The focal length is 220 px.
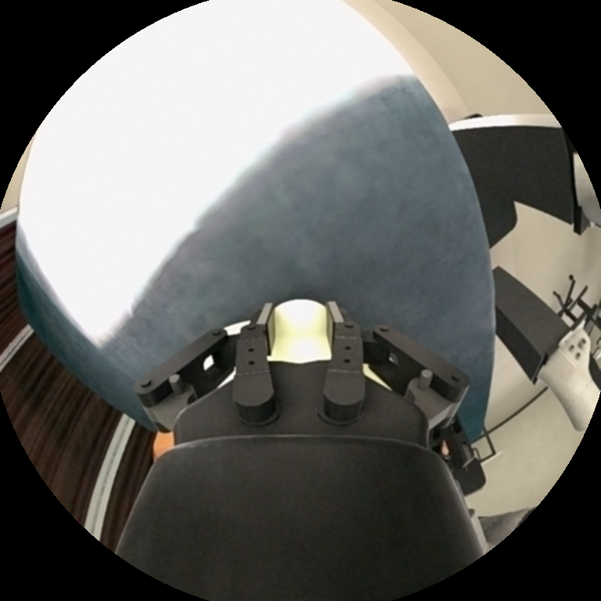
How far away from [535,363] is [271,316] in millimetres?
675

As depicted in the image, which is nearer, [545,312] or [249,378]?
[249,378]

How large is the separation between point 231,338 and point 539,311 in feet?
2.436

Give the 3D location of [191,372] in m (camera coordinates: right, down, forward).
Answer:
(-0.048, 0.031, 0.083)

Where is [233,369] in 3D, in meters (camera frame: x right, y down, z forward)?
(-0.038, 0.039, 0.114)

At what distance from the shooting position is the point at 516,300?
1.368 ft

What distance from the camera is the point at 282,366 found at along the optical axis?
8.3cm

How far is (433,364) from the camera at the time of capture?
75 mm

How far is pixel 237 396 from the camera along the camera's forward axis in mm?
56

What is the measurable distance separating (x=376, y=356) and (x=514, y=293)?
0.702m

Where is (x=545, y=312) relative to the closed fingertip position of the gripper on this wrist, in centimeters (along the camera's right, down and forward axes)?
(68.0, 2.1, 16.8)

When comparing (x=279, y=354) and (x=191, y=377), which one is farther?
(x=279, y=354)

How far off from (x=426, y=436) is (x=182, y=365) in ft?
0.308

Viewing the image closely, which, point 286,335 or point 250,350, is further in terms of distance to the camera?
point 286,335

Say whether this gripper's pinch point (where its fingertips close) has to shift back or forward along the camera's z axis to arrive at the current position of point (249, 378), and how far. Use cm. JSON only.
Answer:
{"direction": "back", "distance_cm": 8.9}

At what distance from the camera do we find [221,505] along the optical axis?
0.015 metres

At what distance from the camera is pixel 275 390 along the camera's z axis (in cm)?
7.0

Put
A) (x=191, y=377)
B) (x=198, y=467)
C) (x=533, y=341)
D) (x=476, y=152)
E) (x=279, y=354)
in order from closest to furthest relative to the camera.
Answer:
(x=198, y=467), (x=191, y=377), (x=279, y=354), (x=476, y=152), (x=533, y=341)

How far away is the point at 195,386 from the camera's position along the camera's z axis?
0.085 metres

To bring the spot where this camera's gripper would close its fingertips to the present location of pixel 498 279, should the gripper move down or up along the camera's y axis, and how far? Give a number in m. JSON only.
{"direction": "up", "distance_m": 0.082}

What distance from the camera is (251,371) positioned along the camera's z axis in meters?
0.071

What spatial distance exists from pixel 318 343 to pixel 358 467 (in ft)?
0.415

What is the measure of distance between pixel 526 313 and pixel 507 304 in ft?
0.239

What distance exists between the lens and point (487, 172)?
24.7 centimetres

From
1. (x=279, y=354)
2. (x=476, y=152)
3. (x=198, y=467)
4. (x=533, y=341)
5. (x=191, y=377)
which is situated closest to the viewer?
(x=198, y=467)

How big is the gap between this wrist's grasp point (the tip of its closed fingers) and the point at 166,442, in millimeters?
341

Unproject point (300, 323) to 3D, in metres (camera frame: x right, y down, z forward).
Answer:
(0.000, 0.015, 0.145)
